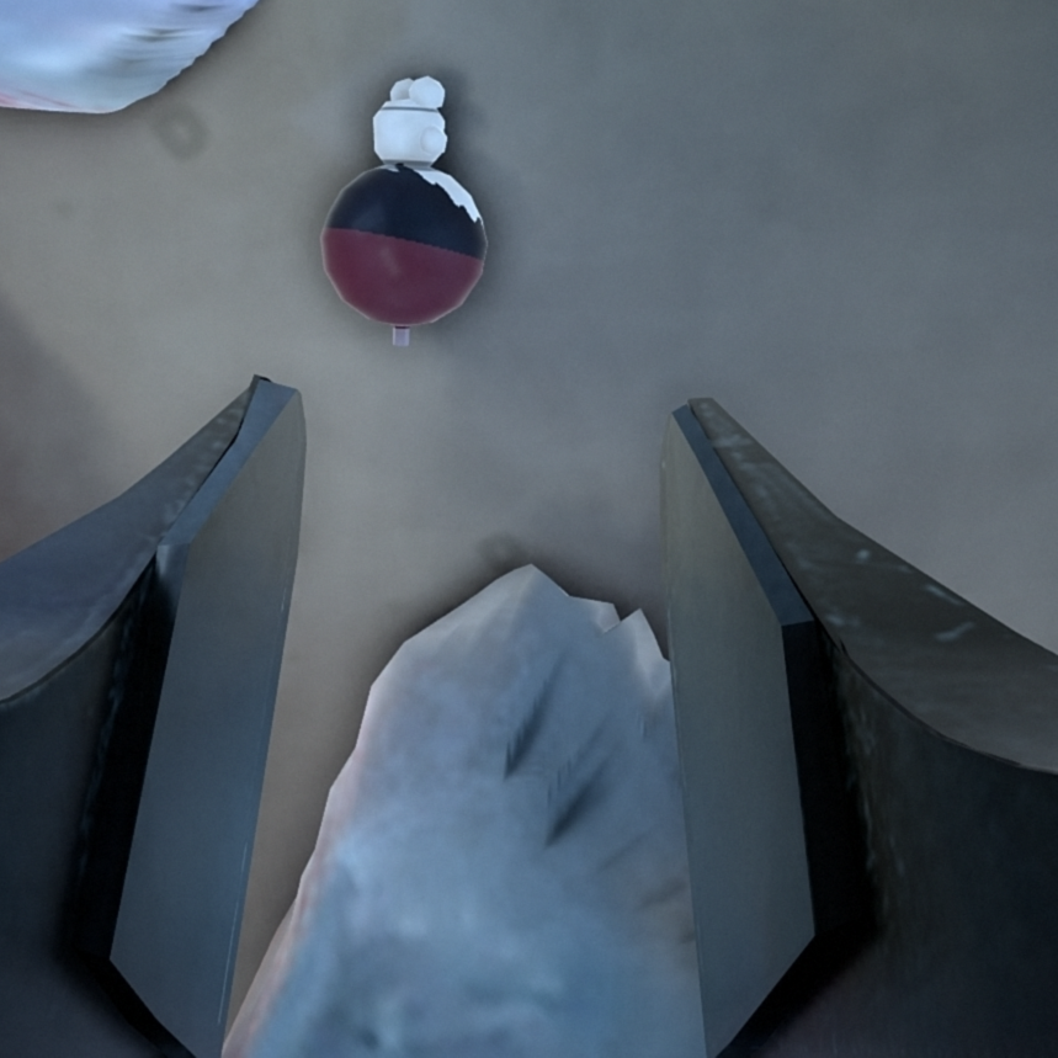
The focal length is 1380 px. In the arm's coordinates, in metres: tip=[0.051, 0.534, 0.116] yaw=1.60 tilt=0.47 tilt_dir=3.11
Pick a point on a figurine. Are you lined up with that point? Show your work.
Figurine: pixel (382, 256)
Spot straight below the gripper: (473, 265)
Offset right in the image ≈ -0.011 m
Offset up in the image ≈ 0.003 m
Image right, in the arm's axes = (cos(yaw), sin(yaw)) = (cos(1.60), sin(1.60)) = (-0.029, 1.000)
Image up, in the arm's axes = (-sin(yaw), cos(yaw)) = (-1.000, -0.029)
Move = offset right · image right + offset up · image up = -0.011 · (-0.029, 1.000) + 0.003 · (-1.000, -0.029) = (-0.003, -0.011) m
New position = tip + move = (0.051, 0.534) + (-0.003, -0.011) = (0.048, 0.523) m
Distance to move = √((-0.003)² + (-0.011)²) = 0.011 m
Lined up (within 0.02 m)? 0.011 < 0.02, so yes
